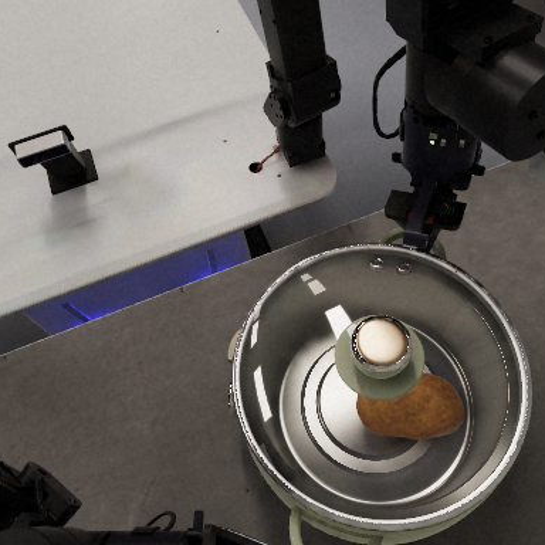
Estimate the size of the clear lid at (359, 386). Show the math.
Actual span: about 23.5 cm
Endpoints: (231, 386), (532, 386)
Apparent span = 532 - 231 = 301 px
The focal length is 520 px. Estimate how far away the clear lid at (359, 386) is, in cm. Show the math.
Depth = focal length * actual span / apparent span = 520 * 23.5 / 301 = 40.6 cm
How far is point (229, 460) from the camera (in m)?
0.537
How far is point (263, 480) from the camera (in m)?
0.525
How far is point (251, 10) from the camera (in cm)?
212.3
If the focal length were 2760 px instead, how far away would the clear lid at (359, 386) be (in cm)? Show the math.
Depth = focal length * actual span / apparent span = 2760 * 23.5 / 301 = 215.5 cm
